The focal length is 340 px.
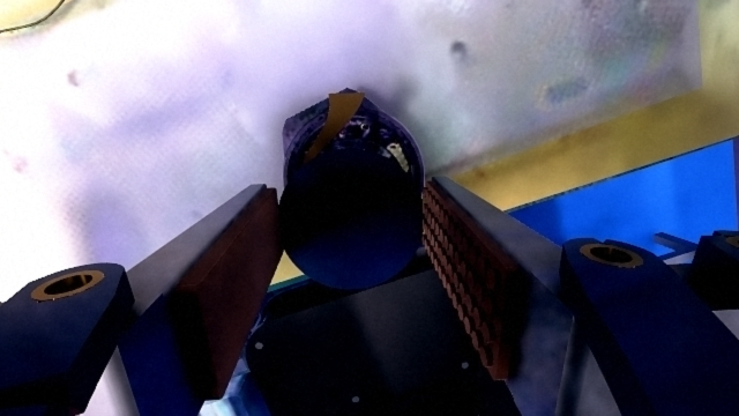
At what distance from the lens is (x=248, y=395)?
25.99 inches

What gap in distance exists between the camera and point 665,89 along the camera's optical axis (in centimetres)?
12.0

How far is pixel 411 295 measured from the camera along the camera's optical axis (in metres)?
0.539

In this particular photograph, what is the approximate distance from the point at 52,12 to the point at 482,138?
0.142m

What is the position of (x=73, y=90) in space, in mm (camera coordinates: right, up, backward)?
(-96, 38, -110)

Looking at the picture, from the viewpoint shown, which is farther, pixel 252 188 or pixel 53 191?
pixel 53 191

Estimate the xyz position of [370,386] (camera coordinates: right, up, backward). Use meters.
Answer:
(0.001, -0.303, -0.574)

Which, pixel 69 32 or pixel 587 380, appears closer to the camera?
pixel 587 380

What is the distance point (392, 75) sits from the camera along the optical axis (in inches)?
4.48

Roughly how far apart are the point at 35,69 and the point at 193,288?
11.7cm

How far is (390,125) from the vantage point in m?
0.108

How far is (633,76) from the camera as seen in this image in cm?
11.8

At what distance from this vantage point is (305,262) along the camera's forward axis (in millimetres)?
101

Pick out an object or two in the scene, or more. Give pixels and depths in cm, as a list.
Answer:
- dark blue disc [346, 198]: 9.7 cm

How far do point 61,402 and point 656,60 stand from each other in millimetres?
166

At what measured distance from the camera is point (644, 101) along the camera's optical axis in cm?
12.0

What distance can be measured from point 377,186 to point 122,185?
0.090 m

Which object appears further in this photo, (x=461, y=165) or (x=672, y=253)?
(x=672, y=253)
